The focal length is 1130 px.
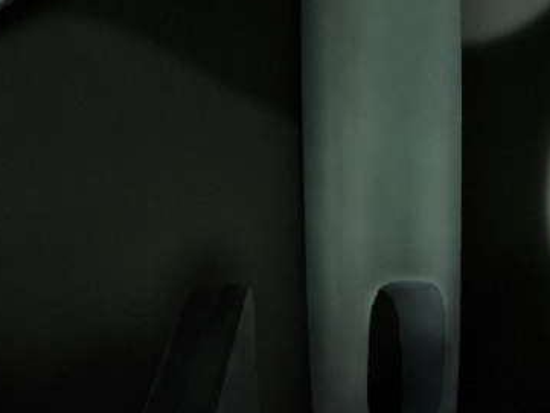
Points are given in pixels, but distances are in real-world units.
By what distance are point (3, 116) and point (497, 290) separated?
76mm

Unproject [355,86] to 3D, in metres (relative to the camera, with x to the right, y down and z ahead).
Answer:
(0.011, -0.017, 0.159)

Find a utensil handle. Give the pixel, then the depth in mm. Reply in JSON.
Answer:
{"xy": [409, 122], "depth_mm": 159}

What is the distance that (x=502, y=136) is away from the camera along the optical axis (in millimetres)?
174

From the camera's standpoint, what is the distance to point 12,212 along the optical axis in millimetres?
174

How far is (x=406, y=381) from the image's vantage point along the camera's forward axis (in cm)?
17.0

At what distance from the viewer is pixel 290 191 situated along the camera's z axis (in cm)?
17.4

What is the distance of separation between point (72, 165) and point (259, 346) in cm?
3.8

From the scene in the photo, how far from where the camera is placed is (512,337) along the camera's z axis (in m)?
0.164

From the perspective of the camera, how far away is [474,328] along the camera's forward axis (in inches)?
6.58

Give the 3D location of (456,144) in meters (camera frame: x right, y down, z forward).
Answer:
(0.026, -0.009, 0.164)

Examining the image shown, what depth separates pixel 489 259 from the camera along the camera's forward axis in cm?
16.9

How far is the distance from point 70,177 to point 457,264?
0.058 metres

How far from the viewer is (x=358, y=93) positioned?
0.519 feet
